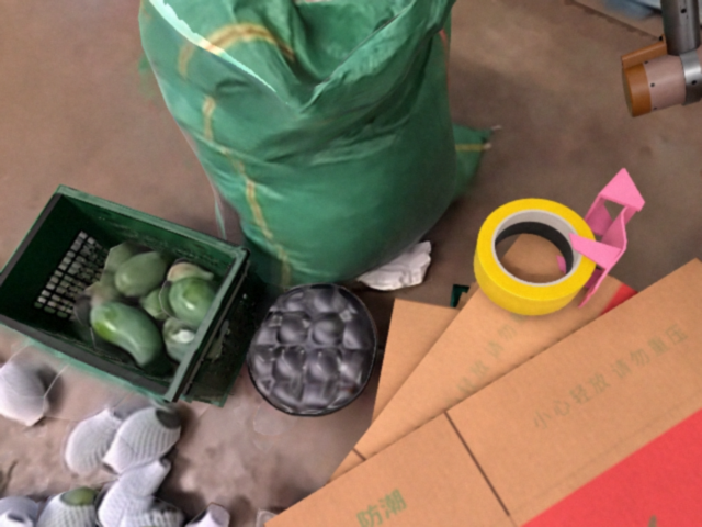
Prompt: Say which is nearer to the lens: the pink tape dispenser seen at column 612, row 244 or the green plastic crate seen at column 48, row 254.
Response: The pink tape dispenser is nearer.

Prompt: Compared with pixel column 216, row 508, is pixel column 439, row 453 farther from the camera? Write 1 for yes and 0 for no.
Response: 0

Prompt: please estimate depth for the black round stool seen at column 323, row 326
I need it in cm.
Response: I'd estimate 104.6cm.

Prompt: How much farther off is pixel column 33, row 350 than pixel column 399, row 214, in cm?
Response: Pixel column 33, row 350 is 22.0cm farther back.

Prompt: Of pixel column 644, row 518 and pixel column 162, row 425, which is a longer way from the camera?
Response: That's pixel column 162, row 425.

